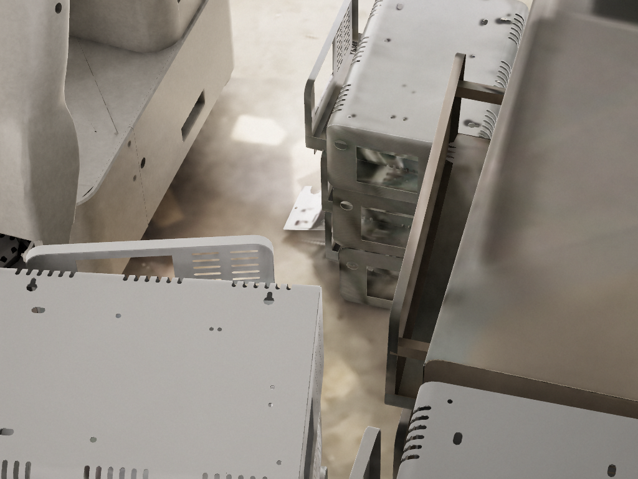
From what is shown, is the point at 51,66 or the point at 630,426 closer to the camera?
the point at 630,426

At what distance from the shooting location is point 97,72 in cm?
220.4

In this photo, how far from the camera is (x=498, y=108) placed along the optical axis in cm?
203.7

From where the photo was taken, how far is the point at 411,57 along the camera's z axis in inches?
81.93

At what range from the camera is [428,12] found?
2.130 metres

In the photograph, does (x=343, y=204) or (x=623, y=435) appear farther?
(x=343, y=204)

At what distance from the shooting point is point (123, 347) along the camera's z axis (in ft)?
4.157

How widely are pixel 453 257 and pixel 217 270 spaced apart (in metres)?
0.357

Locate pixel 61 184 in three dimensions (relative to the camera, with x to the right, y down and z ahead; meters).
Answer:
(-0.251, -0.053, 1.701)

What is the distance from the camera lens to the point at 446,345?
1.344m

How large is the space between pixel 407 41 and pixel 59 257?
33.63 inches

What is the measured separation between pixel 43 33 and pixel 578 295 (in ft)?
1.884

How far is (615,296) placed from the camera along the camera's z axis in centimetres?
136.9

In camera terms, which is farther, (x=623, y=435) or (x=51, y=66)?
(x=51, y=66)

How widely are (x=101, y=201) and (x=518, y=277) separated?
0.835 metres

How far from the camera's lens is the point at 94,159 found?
2.109 meters

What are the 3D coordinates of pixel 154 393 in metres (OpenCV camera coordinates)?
(-0.117, 0.110, 1.240)

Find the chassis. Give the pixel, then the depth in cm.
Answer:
[46,256], 134.1 cm
